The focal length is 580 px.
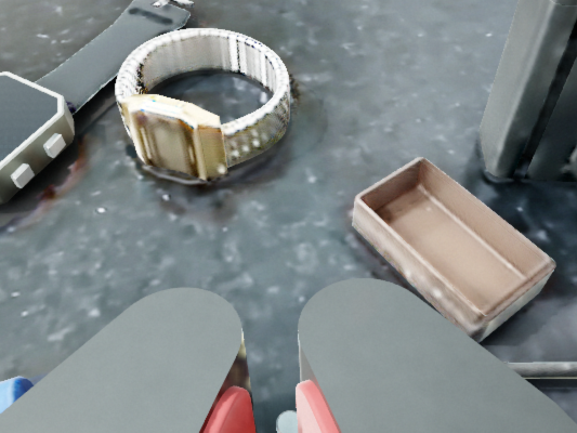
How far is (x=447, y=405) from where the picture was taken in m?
0.093

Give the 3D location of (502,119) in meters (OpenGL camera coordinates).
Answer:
(0.064, 0.029, -0.172)

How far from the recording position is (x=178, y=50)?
21.5cm

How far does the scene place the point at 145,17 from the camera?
0.239m

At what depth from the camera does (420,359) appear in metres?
0.100

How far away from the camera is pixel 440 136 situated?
0.200 m

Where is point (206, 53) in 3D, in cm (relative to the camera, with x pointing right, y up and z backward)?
(-3.1, 6.1, -21.8)

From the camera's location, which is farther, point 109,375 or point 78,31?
point 78,31

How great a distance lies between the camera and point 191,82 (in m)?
0.222

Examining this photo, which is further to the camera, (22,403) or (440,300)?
(440,300)

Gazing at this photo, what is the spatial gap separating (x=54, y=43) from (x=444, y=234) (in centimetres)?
17.6

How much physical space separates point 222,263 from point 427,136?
8.4cm

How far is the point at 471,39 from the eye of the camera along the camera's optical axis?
9.12 inches

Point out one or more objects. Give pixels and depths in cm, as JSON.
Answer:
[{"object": "gold watch", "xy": [218, 149], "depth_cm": 18.2}, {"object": "small brown box", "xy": [508, 273], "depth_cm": 16.3}]

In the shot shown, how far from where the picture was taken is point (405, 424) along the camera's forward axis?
9.1 centimetres

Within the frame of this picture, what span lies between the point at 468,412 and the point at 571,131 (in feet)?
0.355

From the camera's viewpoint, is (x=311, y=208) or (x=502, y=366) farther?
(x=311, y=208)

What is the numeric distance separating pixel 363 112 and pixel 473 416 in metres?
0.136
